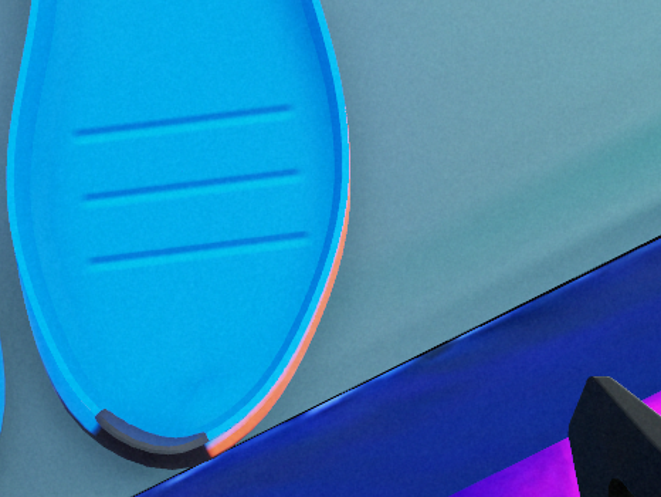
the blue shoe sole @ <119, 85> camera depth - 7 inches
the surface at <145, 438> distance to camera - 6 inches
depth reading for the surface at <153, 276> - 7 inches
point-to-point distance the surface at <153, 276>–the blue shoe sole @ <119, 85> - 2 inches
the surface at <542, 26> distance from viewpoint - 8 inches
the surface at <71, 266> distance from lens - 7 inches
the surface at <641, 74> depth - 8 inches
